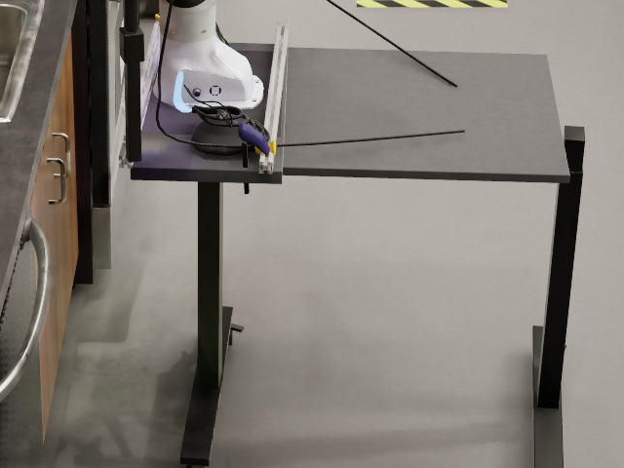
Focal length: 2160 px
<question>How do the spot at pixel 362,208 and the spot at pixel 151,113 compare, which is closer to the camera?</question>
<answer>The spot at pixel 151,113</answer>
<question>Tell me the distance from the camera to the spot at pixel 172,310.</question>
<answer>5.10 meters</answer>
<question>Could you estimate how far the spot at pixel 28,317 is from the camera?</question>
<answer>3.90 meters</answer>
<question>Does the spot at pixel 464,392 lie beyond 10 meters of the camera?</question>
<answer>No</answer>
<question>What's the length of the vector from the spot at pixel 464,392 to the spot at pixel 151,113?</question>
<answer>1.06 meters</answer>
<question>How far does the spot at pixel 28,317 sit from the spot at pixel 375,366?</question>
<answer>1.23 meters</answer>
